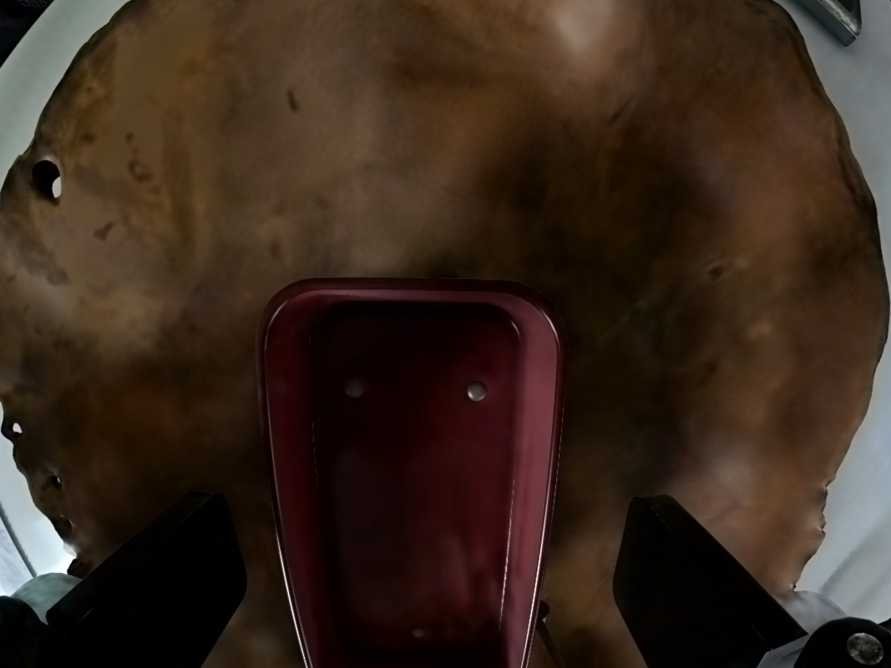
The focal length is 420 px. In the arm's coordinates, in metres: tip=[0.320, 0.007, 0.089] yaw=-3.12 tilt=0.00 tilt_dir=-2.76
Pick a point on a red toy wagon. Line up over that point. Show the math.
Red toy wagon: at (365, 523)
Where the gripper would land: (429, 495)
Offset right in the image ≈ -0.014 m
Offset up in the image ≈ -0.008 m
Image right, in the arm's axes = (cos(yaw), sin(yaw)) = (cos(-3.12), sin(-3.12)) = (-1.000, -0.022)
Image up, in the arm's axes = (-sin(yaw), cos(yaw)) = (0.022, -1.000)
Move = offset right * image right + offset up * image up = -0.014 * (-1.000, -0.022) + (-0.008) * (0.022, -1.000) = (0.014, 0.008) m
New position = tip + move = (0.320, 0.007) + (0.014, 0.008) = (0.334, 0.015) m
Length of the move = sqrt(0.014^2 + 0.008^2) = 0.016 m
Lined up before the move (within 0.02 m)? 0.016 < 0.02, so yes
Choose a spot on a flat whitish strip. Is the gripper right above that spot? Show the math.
Flat whitish strip: at (30, 576)
Where the gripper would land: (429, 495)
Offset right in the image ≈ -0.245 m
Offset up in the image ≈ -0.111 m
Image right, in the arm's axes = (cos(yaw), sin(yaw)) = (cos(-3.12), sin(-3.12)) = (-1.000, -0.022)
Image up, in the arm's axes = (-sin(yaw), cos(yaw)) = (0.022, -1.000)
Move = offset right * image right + offset up * image up = -0.245 * (-1.000, -0.022) + (-0.111) * (0.022, -1.000) = (0.243, 0.116) m
New position = tip + move = (0.320, 0.007) + (0.243, 0.116) = (0.563, 0.123) m
Length of the move = sqrt(0.243^2 + 0.116^2) = 0.269 m
Lined up (within 0.02 m)? 0.269 >= 0.02, so no
